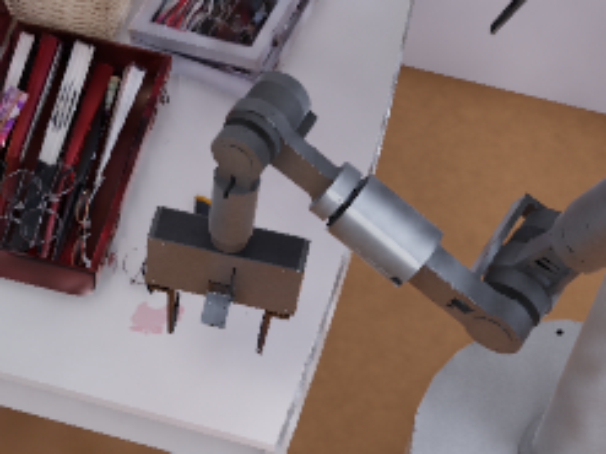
**Question:** how far the thin black slab at pixel (87, 158) from pixel (442, 173)
Measure in metres. Return JSON.
**Answer:** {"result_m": 1.15}

**Question:** How far is pixel (442, 173) beyond pixel (310, 276) as seen from the camera in metres? Return JSON.
**Answer:** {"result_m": 1.06}

**Question:** Is pixel (585, 150) further back in the scene than the thin black slab at pixel (87, 158)? Return JSON.
**Answer:** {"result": true}

